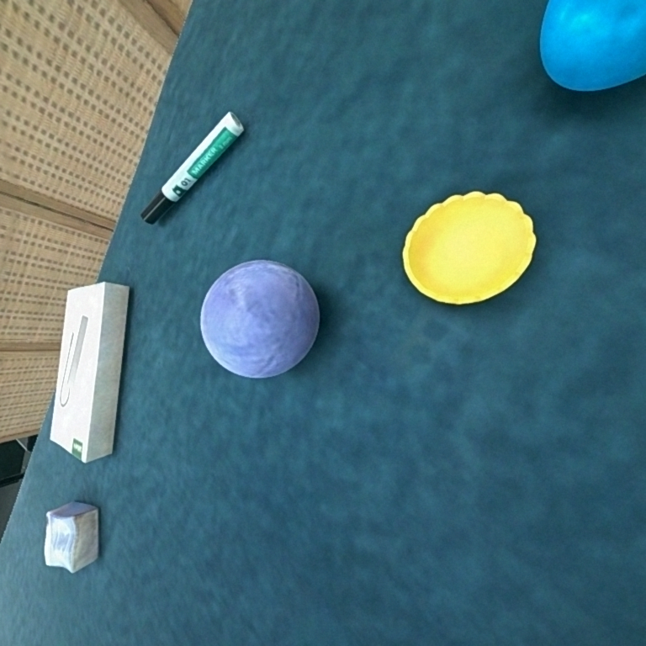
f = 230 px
**Which of these is closer to the viewer: the white flat box at pixel (x=90, y=340) or the white marker at pixel (x=177, y=187)?**
the white marker

**From this vantage point, how far off is the purple ball at pixel (x=265, y=299)?**
~10 cm

**I want to know how far the yellow scalloped shell at pixel (x=444, y=250) is from the camera.**
~11 cm

**Depth reading at the spot at pixel (x=95, y=177)?**
~56 cm

**Given 100 cm, is the spot at pixel (x=20, y=230) nearer the camera than that? Write 1 for yes and 0 for no.**
1

